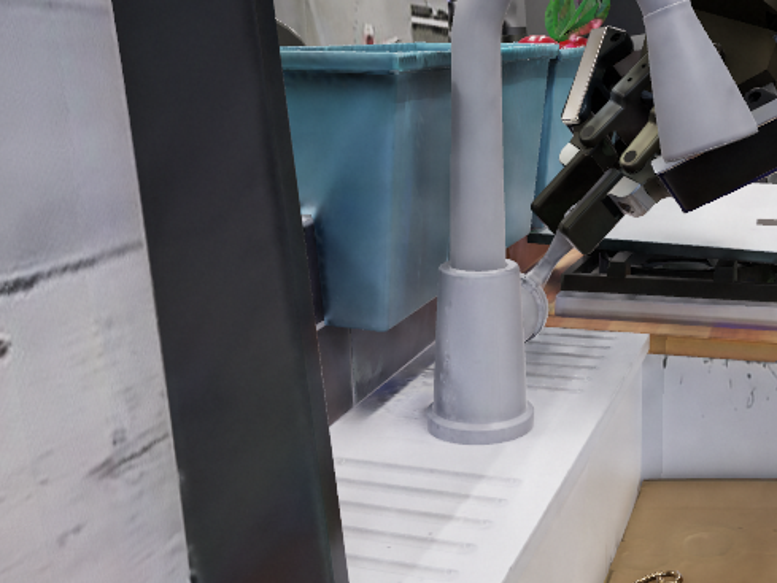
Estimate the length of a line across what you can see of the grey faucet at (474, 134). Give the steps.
Physical size ~ 2.1 cm
Opposite edges: (451, 134), (501, 136)
Size in the image = sqrt((501 - 451)**2 + (136 - 134)**2) = 50 px
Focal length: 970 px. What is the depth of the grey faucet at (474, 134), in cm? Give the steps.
Depth = focal length * physical size / size in the image = 970 * 2.1 / 50 = 40.7 cm
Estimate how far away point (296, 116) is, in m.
0.405
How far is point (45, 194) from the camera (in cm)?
23.3
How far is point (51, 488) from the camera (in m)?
0.239
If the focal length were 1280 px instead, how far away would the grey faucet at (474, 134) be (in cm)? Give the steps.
Depth = focal length * physical size / size in the image = 1280 * 2.1 / 50 = 53.8 cm
